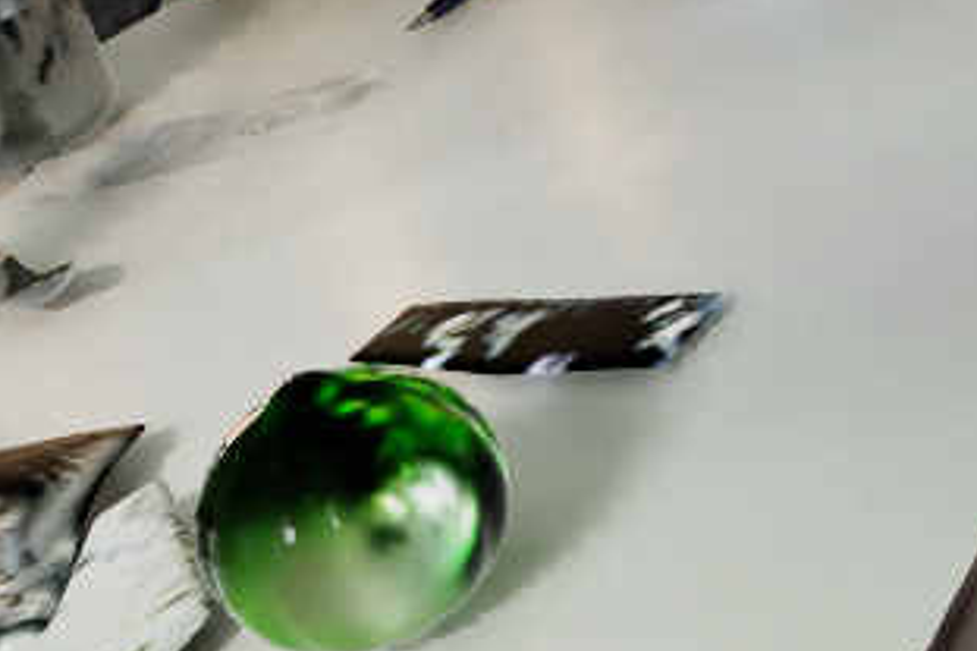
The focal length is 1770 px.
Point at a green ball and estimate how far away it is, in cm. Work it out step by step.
Pixel: (356, 507)
Edges: (194, 511), (508, 511)
Apparent size = 508 − 194 = 314 px
Actual size ≈ 6.2 cm
Depth = focal length × actual size / apparent size = 1770 × 6.2 / 314 = 34.9 cm
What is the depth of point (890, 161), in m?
0.496
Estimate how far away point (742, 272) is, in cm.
46.3
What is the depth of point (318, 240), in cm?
60.9
